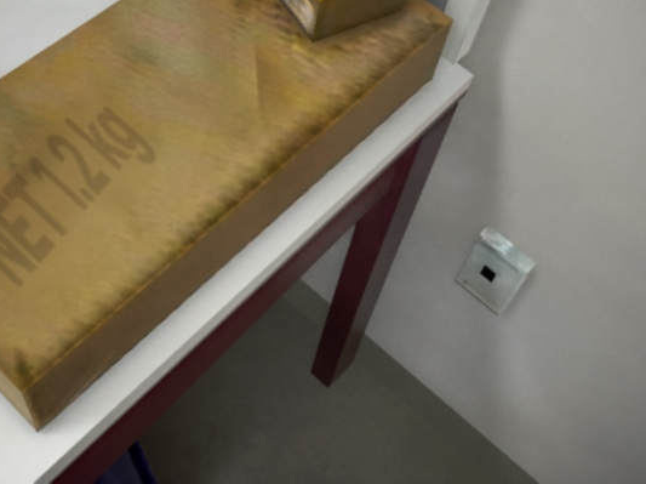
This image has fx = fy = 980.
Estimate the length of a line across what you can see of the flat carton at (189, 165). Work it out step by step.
Real size ≈ 20.4 cm
Edge pixels: (70, 32), (254, 238)
Apparent size = √((254 − 70)² + (238 − 32)²) = 276 px
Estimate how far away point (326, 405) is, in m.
1.480
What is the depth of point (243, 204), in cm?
67.8
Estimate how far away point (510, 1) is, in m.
0.816
